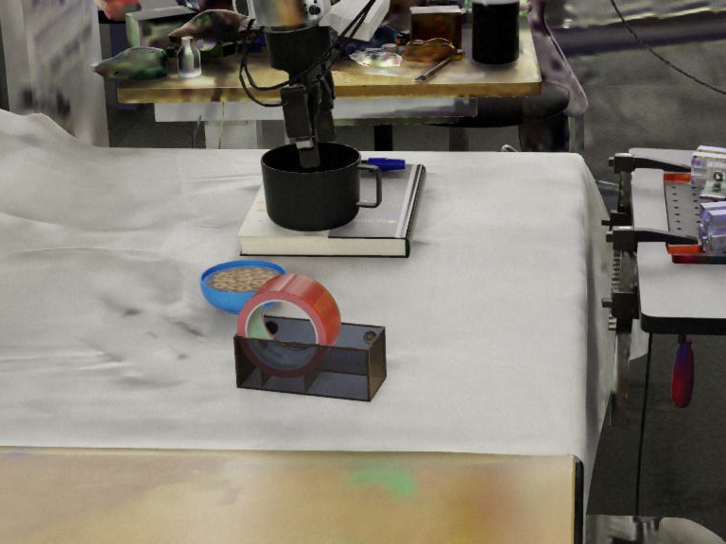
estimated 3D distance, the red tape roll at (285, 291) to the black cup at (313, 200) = 0.4 m
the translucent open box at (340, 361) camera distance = 1.7 m
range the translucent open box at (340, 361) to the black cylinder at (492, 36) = 1.1 m
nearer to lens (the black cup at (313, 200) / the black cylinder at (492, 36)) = The black cup
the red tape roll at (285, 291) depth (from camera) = 1.7 m
